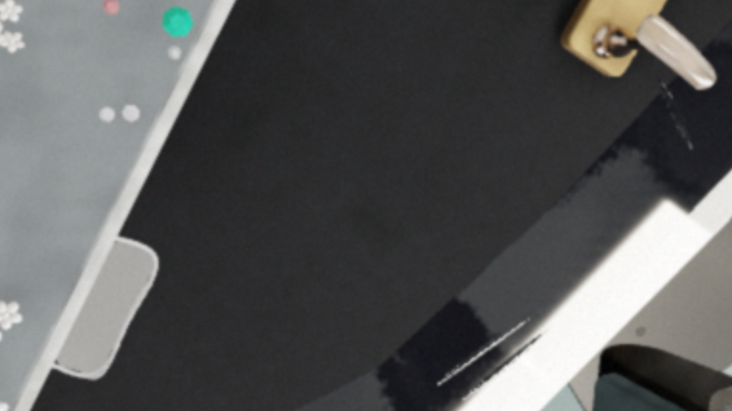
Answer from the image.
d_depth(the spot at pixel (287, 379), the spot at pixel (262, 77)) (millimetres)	29
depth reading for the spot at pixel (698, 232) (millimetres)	211
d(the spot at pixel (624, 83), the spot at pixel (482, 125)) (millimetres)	46
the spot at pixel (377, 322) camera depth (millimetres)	180
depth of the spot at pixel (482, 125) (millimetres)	172
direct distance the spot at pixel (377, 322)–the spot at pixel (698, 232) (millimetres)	113
